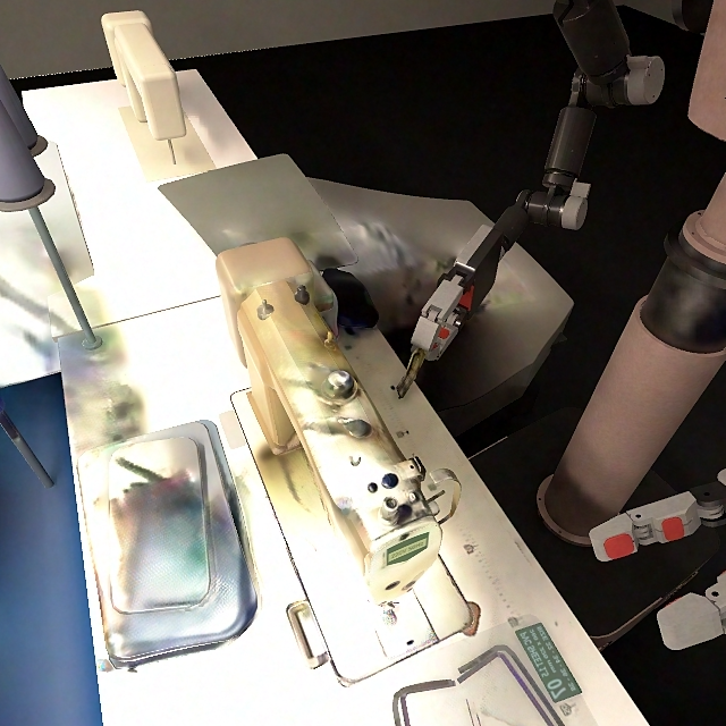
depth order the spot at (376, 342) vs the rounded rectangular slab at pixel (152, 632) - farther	the spot at (376, 342)
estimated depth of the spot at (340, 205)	147.6 cm
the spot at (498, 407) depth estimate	154.6 cm
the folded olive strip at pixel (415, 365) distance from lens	93.4 cm
